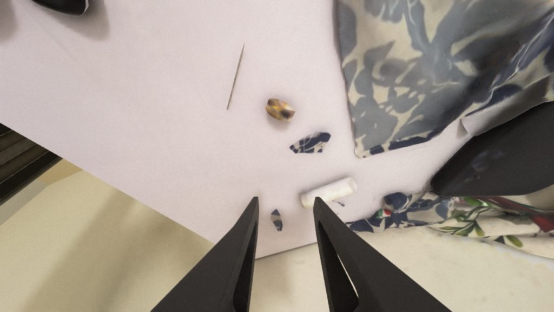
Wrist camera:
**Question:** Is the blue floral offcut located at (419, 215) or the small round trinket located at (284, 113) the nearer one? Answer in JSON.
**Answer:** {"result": "small round trinket"}

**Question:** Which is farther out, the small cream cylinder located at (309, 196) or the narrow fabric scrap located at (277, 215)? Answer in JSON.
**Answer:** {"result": "narrow fabric scrap"}

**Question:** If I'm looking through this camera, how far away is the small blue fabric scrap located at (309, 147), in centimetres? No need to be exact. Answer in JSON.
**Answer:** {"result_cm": 13}

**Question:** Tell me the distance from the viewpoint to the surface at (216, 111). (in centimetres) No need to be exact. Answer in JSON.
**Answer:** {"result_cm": 11}

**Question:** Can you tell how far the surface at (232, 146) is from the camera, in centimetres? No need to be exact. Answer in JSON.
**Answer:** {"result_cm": 13}

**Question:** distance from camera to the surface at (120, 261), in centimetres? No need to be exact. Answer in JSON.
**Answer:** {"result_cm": 40}

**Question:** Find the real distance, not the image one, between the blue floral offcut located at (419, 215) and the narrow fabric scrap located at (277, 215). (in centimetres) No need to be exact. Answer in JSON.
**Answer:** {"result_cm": 18}

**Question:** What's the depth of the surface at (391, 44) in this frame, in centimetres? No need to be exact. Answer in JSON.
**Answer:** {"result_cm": 8}

